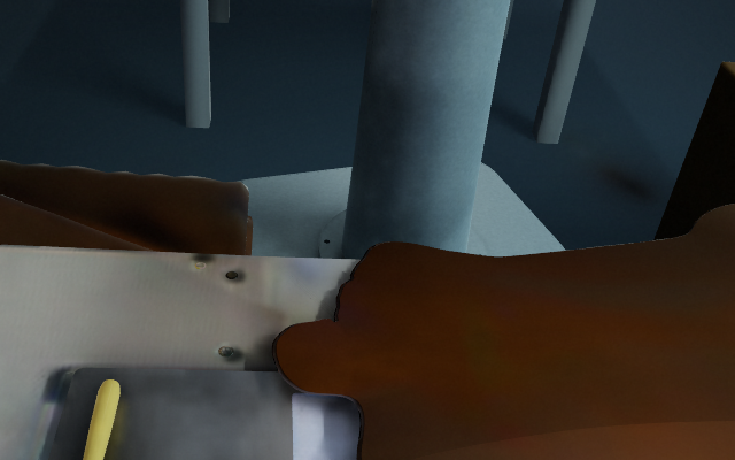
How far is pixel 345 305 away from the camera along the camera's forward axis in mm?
502

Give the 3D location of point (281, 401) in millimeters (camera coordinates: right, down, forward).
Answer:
(-47, 95, 444)

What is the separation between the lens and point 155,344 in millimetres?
476

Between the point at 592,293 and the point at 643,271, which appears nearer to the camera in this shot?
the point at 592,293

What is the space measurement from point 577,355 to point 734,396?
0.078 m

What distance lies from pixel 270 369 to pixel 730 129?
1.247 meters

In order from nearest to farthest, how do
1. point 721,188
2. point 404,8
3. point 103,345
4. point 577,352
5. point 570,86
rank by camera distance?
point 577,352
point 103,345
point 404,8
point 721,188
point 570,86

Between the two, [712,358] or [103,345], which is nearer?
[712,358]

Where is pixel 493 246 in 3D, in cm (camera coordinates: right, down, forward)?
(19.2, 2.5, 122.7)

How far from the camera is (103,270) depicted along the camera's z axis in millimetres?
524

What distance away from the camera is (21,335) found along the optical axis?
47.2 cm

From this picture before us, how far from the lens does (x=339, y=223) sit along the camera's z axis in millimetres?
1222

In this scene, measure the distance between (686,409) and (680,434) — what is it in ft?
0.055

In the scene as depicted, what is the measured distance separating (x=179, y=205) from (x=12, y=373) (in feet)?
1.033

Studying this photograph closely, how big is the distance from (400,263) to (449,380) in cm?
12.2

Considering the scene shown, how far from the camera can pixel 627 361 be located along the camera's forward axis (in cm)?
42.6

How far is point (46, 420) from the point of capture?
425 millimetres

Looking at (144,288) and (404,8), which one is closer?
(144,288)

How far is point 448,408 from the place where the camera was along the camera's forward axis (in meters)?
0.409

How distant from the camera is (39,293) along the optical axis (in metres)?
0.501

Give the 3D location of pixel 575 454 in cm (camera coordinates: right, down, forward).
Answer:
(9.7, 10.4, 37.2)

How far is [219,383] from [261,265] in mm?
112

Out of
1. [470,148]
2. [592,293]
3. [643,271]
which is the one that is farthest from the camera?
[470,148]
